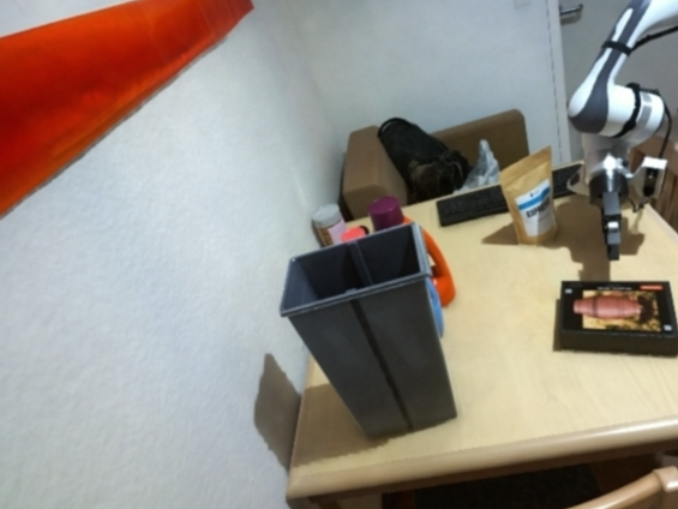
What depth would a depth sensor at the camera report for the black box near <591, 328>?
847 millimeters
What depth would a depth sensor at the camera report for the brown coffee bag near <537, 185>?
1106 millimeters
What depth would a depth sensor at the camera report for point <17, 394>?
454 millimeters
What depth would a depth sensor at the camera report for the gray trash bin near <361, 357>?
764 millimeters
